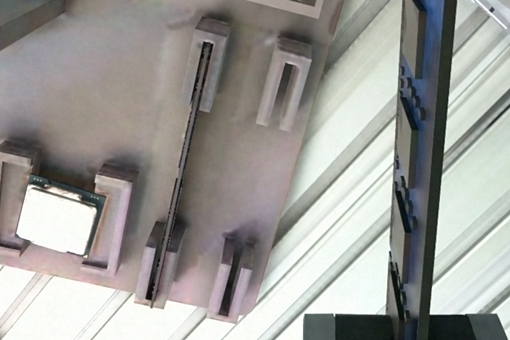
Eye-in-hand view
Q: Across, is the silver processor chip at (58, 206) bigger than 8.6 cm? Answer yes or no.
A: no
